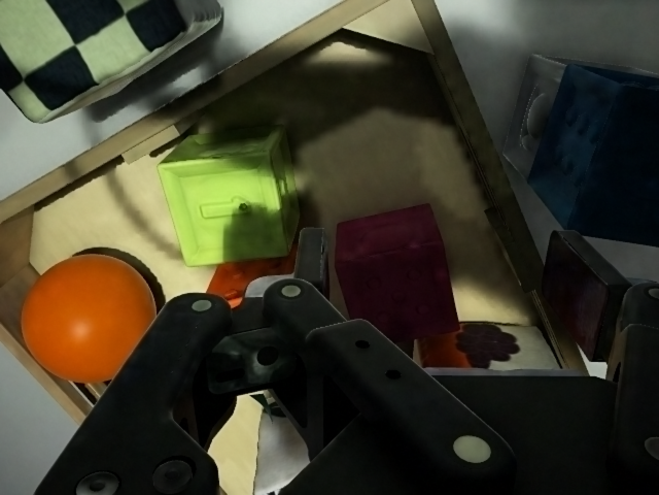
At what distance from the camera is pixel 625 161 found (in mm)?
194

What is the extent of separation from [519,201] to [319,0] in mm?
154

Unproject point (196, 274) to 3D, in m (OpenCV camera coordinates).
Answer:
(-0.082, 0.017, 0.336)

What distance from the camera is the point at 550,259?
0.161 meters

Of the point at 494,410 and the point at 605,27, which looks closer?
the point at 494,410

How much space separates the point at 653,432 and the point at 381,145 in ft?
0.774

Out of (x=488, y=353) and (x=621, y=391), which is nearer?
(x=621, y=391)

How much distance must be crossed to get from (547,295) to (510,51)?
0.163m

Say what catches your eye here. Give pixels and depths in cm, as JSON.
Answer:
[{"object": "orange fruit", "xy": [110, 309], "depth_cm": 28.4}, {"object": "dark magenta cube", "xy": [376, 250], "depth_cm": 27.9}, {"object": "lime green cube", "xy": [214, 195], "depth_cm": 26.1}]

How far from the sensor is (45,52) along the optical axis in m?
0.207

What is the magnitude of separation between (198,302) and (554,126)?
0.183 meters

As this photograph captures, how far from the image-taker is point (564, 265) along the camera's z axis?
0.151 m

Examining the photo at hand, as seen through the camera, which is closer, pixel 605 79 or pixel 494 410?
pixel 494 410

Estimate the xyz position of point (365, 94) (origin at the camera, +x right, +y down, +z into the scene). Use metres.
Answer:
(0.019, -0.080, 0.285)

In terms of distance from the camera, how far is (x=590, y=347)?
13.7 centimetres

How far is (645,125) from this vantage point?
7.44 inches

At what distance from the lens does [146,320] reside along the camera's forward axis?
303 mm

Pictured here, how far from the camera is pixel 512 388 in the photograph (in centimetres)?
9.4
